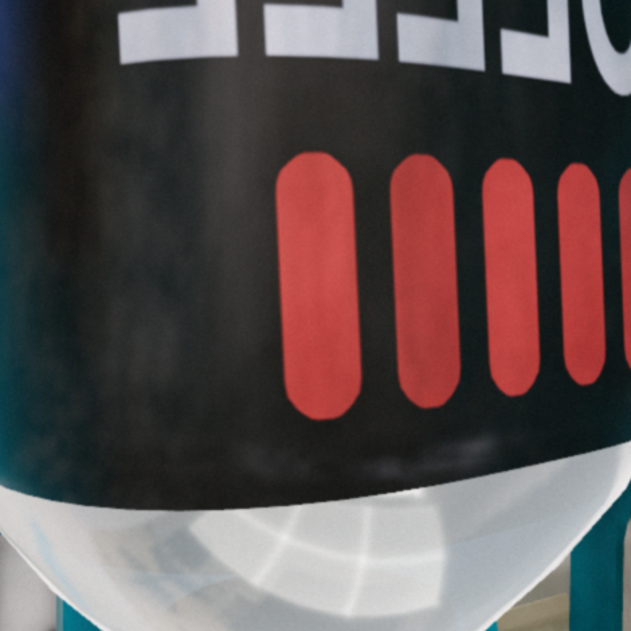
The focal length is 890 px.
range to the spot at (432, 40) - 6.1 cm
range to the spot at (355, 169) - 5.8 cm
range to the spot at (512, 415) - 6.5 cm
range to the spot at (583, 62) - 6.9 cm
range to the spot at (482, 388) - 6.3 cm
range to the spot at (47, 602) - 11.9 cm
